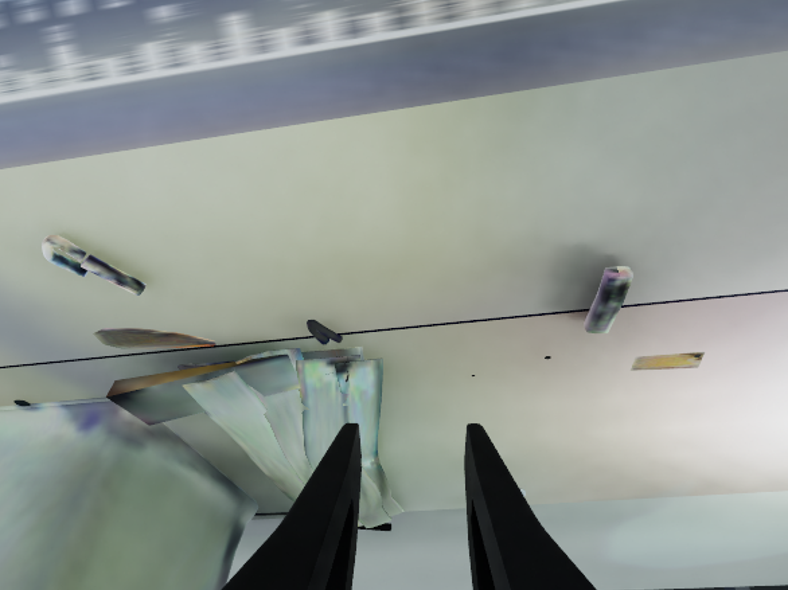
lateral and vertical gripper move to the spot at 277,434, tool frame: 2.1 inches to the left, 2.5 inches down
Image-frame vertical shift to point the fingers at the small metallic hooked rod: Up
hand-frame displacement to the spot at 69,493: 4.8 inches to the left, 2.8 inches down, 1.4 inches forward
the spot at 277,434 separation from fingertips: 3.9 inches
